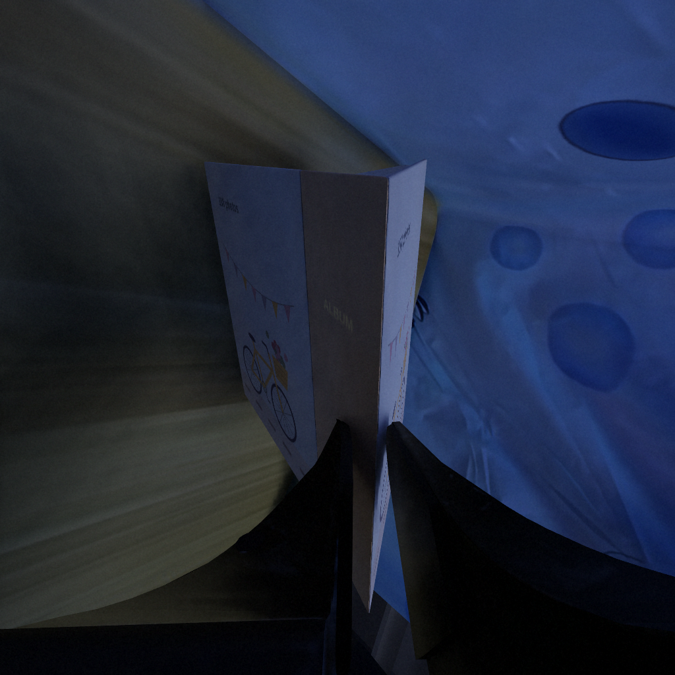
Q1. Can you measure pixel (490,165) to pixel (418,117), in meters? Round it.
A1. approx. 0.08 meters

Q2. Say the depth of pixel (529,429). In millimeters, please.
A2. approx. 443 millimeters

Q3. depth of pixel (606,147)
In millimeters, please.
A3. approx. 211 millimeters

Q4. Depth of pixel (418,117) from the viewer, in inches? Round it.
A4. approx. 10 inches

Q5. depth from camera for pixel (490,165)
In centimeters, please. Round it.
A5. approx. 29 centimeters

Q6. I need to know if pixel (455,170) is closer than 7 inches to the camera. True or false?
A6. false

